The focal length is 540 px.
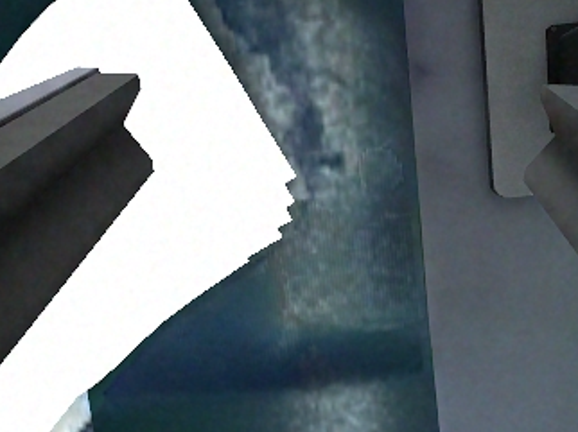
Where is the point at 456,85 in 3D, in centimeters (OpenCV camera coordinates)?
(32.6, -25.3, 104.0)

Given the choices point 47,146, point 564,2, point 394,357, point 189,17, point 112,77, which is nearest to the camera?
point 47,146

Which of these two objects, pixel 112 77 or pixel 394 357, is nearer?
pixel 112 77

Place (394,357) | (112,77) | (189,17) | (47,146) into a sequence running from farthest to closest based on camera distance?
(394,357), (189,17), (112,77), (47,146)

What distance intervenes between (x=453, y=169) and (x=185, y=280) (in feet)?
2.75

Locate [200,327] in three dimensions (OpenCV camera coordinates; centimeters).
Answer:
(-5.3, 6.8, 33.3)

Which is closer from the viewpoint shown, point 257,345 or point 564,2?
point 257,345

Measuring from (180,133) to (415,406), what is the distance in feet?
0.70

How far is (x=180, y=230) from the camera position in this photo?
31.2 cm

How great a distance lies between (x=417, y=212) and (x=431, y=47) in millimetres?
814

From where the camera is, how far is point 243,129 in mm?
304

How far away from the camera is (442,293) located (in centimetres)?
108.3

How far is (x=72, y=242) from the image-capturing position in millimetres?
80

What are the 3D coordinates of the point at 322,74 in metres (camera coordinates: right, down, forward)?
(0.019, -0.080, 0.312)

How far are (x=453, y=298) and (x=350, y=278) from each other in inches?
32.59

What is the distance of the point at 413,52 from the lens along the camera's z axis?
1.04 m

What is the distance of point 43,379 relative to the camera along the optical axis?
0.34 meters

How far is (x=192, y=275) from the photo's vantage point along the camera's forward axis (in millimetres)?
321

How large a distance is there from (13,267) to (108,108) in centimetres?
3.3

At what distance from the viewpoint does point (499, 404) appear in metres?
1.10

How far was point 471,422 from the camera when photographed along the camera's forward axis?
1.11 m

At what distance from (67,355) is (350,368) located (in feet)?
0.56

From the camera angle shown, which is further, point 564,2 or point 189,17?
point 564,2
